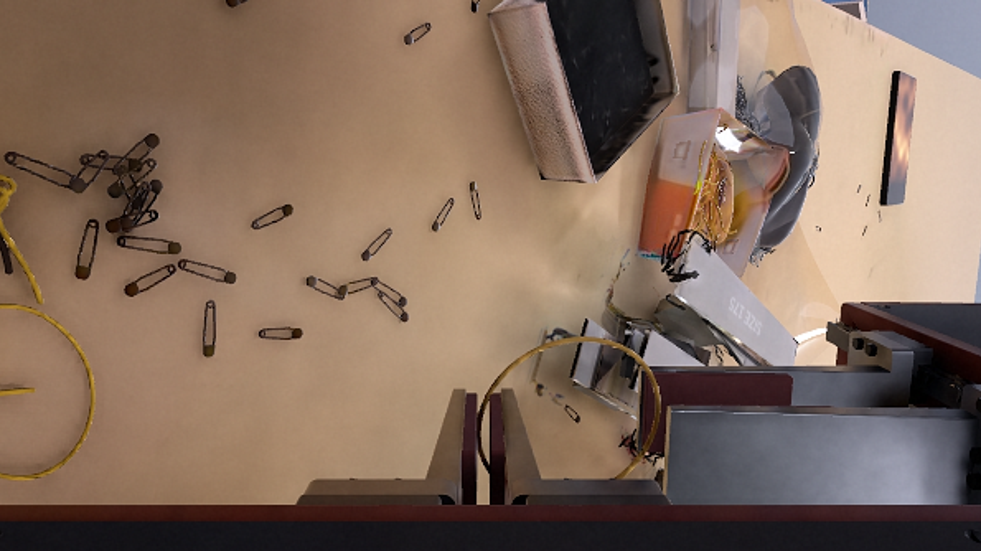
Tell me whether the printed tag at [770, 340] is left or right of the end effector.

Right

How far left or right, up or down, and forward or back must the fingertips move to reach the open box at [528, 28]?

0.02 m right, 0.13 m up and 0.16 m forward

How far forward is the printed tag at [770, 340], measured from the fingertips along where the gripper points?

0.25 m

